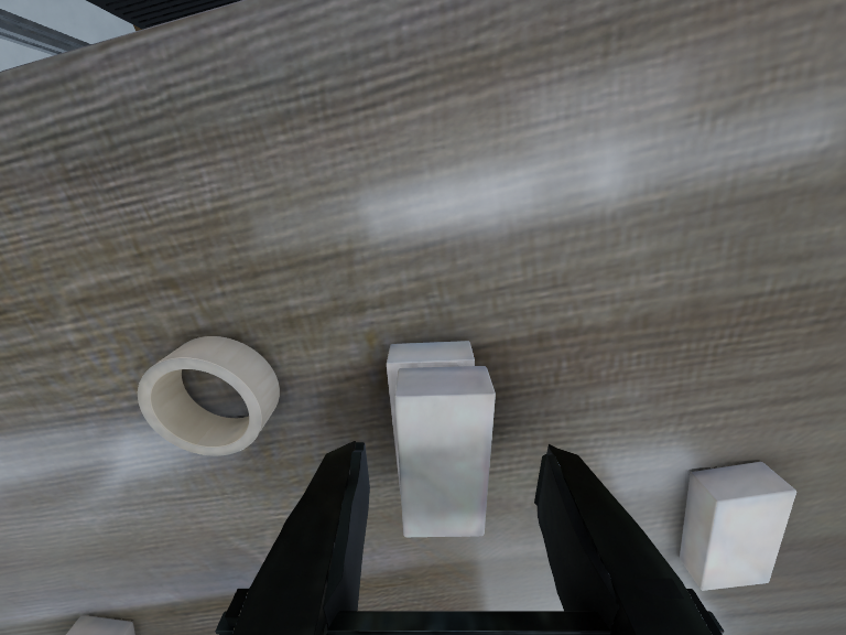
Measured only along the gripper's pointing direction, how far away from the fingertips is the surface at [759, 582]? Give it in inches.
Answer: 0.5 inches.
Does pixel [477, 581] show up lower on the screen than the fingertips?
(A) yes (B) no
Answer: A
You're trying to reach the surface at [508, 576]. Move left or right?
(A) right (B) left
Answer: A
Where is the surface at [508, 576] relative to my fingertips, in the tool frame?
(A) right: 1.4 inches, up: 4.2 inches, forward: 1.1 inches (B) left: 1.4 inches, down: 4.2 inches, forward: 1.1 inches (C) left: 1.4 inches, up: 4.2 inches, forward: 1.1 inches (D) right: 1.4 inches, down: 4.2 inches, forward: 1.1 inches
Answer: D
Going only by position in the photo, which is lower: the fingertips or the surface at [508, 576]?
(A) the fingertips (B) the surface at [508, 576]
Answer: B
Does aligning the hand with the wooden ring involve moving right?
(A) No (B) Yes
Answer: A
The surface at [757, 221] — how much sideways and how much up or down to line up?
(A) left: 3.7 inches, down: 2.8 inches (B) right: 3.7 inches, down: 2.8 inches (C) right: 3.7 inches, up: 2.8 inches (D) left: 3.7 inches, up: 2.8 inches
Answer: C
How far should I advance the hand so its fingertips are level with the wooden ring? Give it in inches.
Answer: 0.8 inches.
